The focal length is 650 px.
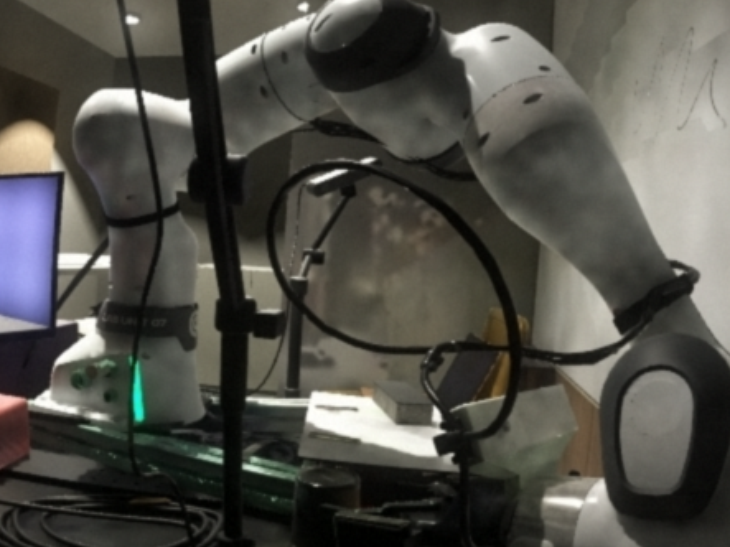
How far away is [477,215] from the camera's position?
187.5cm

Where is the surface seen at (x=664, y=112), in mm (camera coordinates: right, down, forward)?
(447, -249, 892)

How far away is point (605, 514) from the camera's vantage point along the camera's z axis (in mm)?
353

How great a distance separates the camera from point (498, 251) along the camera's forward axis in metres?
1.875

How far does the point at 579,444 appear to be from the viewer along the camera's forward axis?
1244mm

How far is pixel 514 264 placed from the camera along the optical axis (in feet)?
6.145

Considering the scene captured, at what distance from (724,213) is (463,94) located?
0.395 meters

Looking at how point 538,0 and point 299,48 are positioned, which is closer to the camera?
point 299,48

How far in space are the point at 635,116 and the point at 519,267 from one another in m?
0.877

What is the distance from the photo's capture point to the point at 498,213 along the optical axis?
6.134ft

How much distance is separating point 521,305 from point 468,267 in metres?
0.193

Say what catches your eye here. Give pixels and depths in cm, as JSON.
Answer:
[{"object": "dark grey eraser", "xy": [396, 407], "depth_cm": 81.1}, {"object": "black cable coil", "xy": [99, 501], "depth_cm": 59.4}]

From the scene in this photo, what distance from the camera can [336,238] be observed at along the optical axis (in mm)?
1910

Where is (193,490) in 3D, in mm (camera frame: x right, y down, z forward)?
(-183, 224, 643)

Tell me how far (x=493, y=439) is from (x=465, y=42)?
0.324 meters

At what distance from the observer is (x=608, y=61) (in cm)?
120.8

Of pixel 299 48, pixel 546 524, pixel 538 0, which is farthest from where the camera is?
pixel 538 0
